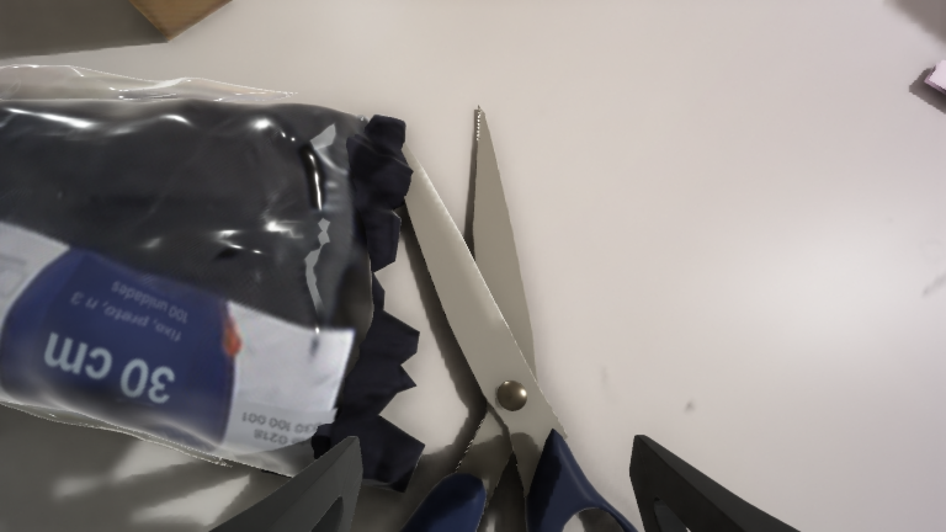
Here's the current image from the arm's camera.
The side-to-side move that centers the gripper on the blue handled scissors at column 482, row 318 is 0.4 centimetres left.
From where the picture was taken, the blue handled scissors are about 14.3 centimetres away.
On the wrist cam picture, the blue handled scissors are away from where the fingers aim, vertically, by 2.1 centimetres up.
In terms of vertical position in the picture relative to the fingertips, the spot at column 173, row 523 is further down.
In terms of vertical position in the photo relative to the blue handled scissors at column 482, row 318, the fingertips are further down.
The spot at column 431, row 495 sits 3.7 centimetres from the gripper's fingertips.
